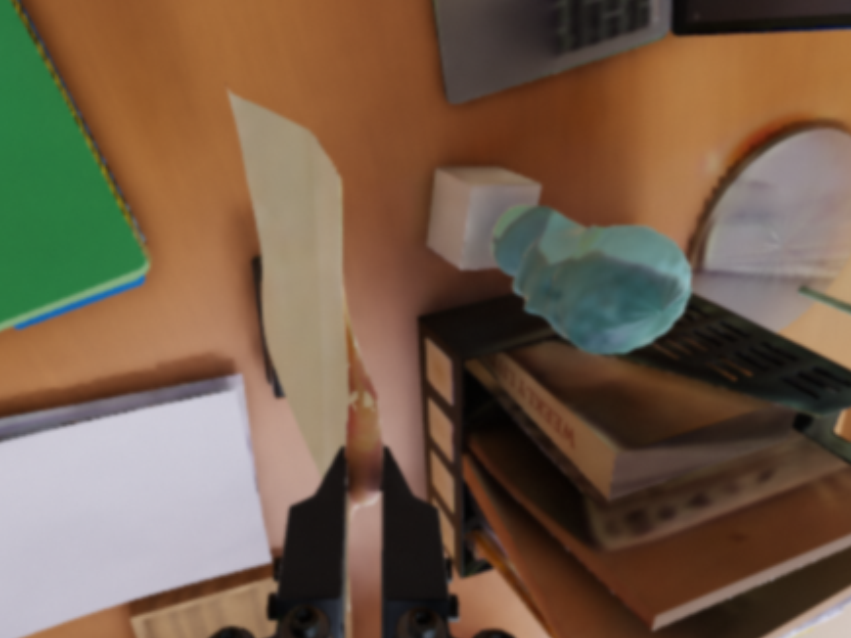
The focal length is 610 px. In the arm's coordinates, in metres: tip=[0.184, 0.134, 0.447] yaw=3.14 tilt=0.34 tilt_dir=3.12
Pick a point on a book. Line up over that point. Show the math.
Book: at (638, 411)
Spot straight below the gripper: (209, 176)
Error right in the image ≈ 0.264 m
Error up in the image ≈ -0.145 m
Image right, in the arm's axes = (cos(yaw), sin(yaw)) = (cos(3.14), sin(3.14)) = (-1.000, 0.002)
Image up, in the arm's axes = (-sin(yaw), cos(yaw)) = (-0.002, -1.000)
Move = error right × image right + error up × image up = 0.264 × (-1.000, 0.002) + (-0.145) × (-0.002, -1.000) = (-0.264, 0.146) m
New position = tip + move = (0.184, 0.134) + (-0.264, 0.146) = (-0.080, 0.280) m
Distance to move = √((-0.264)² + 0.146²) = 0.302 m
Lined up before the move (within 0.02 m)? 0.302 ≥ 0.02, so no
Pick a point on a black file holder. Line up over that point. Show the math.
Black file holder: at (822, 378)
Spot straight below the gripper: (209, 176)
Error right in the image ≈ 0.401 m
Error up in the image ≈ -0.126 m
Image right, in the arm's axes = (cos(yaw), sin(yaw)) = (cos(3.14), sin(3.14)) = (-1.000, 0.002)
Image up, in the arm's axes = (-sin(yaw), cos(yaw)) = (-0.002, -1.000)
Move = error right × image right + error up × image up = 0.401 × (-1.000, 0.002) + (-0.126) × (-0.002, -1.000) = (-0.401, 0.127) m
New position = tip + move = (0.184, 0.134) + (-0.401, 0.127) = (-0.217, 0.261) m
Distance to move = √((-0.401)² + 0.127²) = 0.421 m
Lined up before the move (within 0.02 m)? 0.421 ≥ 0.02, so no
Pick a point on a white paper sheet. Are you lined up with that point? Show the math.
White paper sheet: at (106, 482)
Spot straight below the gripper: (209, 176)
Error right in the image ≈ -0.123 m
Error up in the image ≈ -0.255 m
Image right, in the arm's axes = (cos(yaw), sin(yaw)) = (cos(3.14), sin(3.14)) = (-1.000, 0.002)
Image up, in the arm's axes = (-sin(yaw), cos(yaw)) = (-0.002, -1.000)
Move = error right × image right + error up × image up = -0.123 × (-1.000, 0.002) + (-0.255) × (-0.002, -1.000) = (0.124, 0.255) m
New position = tip + move = (0.184, 0.134) + (0.124, 0.255) = (0.308, 0.389) m
Distance to move = √(0.124² + 0.255²) = 0.284 m
Lined up (within 0.02 m)? 0.284 ≥ 0.02, so no
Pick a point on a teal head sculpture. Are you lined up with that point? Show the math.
Teal head sculpture: at (646, 267)
Spot straight below the gripper: (209, 176)
Error right in the image ≈ 0.218 m
Error up in the image ≈ -0.020 m
Image right, in the arm's axes = (cos(yaw), sin(yaw)) = (cos(3.14), sin(3.14)) = (-1.000, 0.002)
Image up, in the arm's axes = (-sin(yaw), cos(yaw)) = (-0.002, -1.000)
Move = error right × image right + error up × image up = 0.218 × (-1.000, 0.002) + (-0.020) × (-0.002, -1.000) = (-0.218, 0.020) m
New position = tip + move = (0.184, 0.134) + (-0.218, 0.020) = (-0.034, 0.154) m
Distance to move = √((-0.218)² + 0.020²) = 0.219 m
Lined up (within 0.02 m)? 0.219 ≥ 0.02, so no
